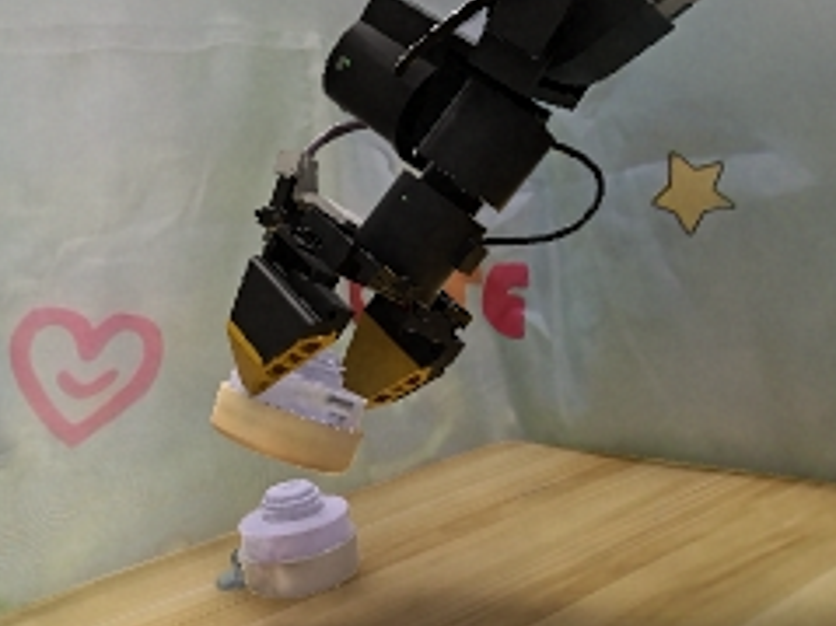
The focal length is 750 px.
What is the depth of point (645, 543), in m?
0.487
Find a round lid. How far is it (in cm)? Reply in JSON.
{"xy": [309, 547], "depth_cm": 50.1}
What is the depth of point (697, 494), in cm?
55.5
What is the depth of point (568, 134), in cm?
64.9
